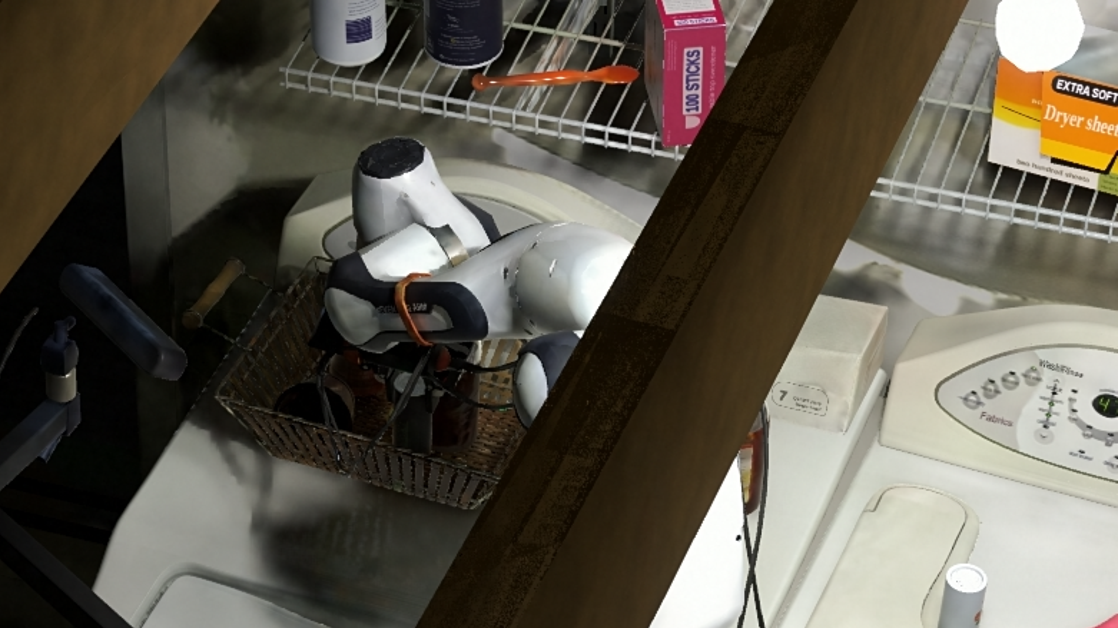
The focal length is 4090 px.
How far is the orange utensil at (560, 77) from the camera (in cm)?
433.5
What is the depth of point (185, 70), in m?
4.813
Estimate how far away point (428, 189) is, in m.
3.951
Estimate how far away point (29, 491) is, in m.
5.383
